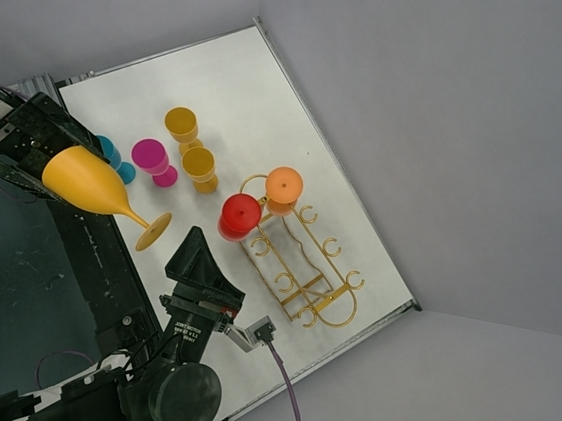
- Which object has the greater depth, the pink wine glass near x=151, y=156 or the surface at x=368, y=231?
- the surface at x=368, y=231
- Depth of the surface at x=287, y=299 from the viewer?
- 80.3 cm
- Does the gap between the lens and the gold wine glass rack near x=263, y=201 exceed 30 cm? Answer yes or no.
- yes
